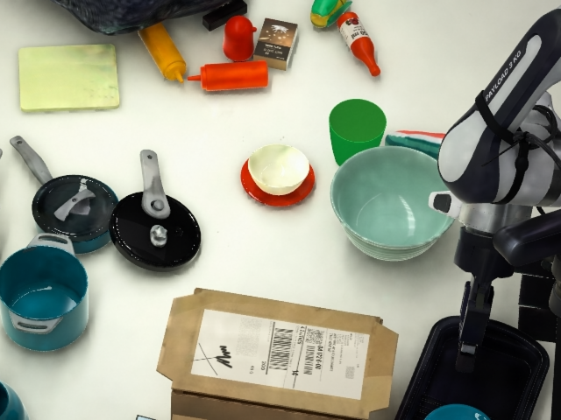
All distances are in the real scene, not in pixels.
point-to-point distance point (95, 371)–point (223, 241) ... 0.26 m
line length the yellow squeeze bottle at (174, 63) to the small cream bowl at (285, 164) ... 0.22 m
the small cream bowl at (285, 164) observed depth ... 2.85 m
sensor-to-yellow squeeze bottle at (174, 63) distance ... 2.93 m
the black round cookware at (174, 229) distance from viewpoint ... 2.76 m
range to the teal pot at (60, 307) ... 2.70 m
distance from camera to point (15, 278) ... 2.69 m
